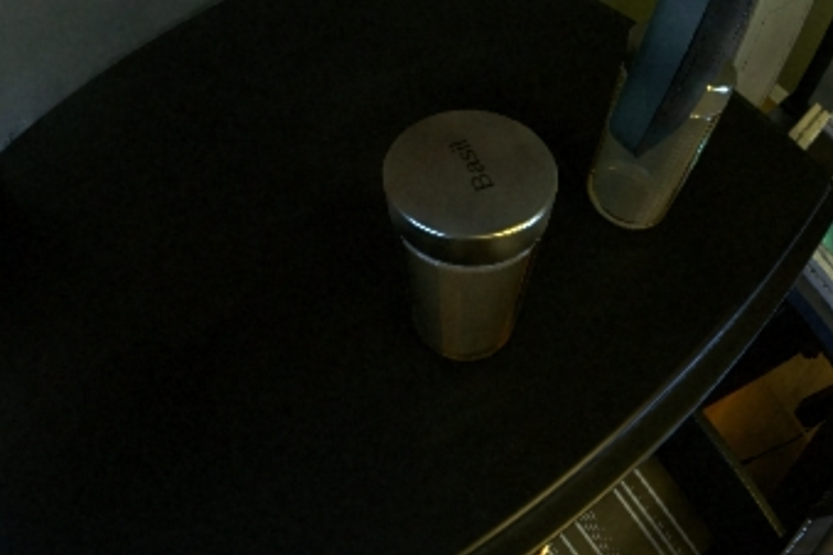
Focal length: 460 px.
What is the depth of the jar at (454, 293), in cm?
14.6
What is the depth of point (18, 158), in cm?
30.6
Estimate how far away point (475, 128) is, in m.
0.11
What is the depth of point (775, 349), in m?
0.63
